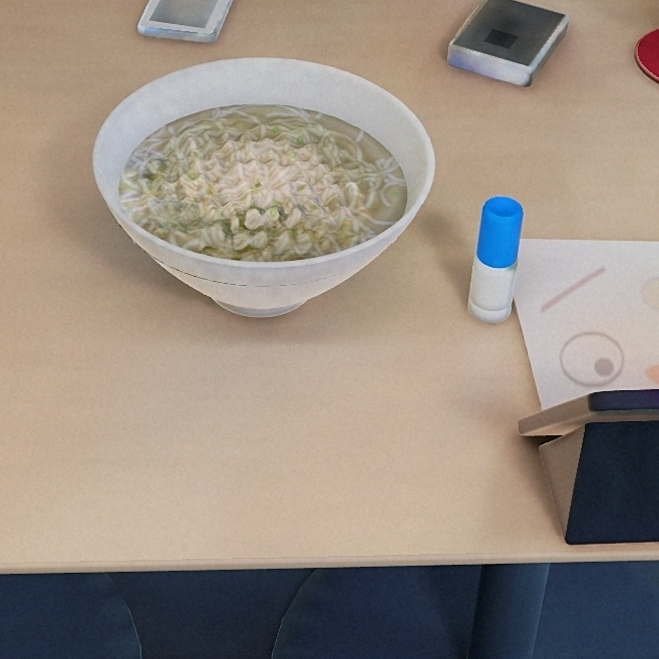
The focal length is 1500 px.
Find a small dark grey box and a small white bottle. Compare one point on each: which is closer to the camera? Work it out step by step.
Small dark grey box: pixel (499, 43), depth ~ 115.7 cm
Small white bottle: pixel (485, 307), depth ~ 93.0 cm
Comparison: 93.0 < 115.7
Answer: small white bottle
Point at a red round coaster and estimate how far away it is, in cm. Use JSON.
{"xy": [658, 56], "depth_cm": 116.9}
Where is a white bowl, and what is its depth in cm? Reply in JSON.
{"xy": [232, 208], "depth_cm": 89.9}
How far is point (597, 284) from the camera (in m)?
0.961
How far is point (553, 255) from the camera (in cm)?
98.4
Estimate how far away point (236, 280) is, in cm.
84.4
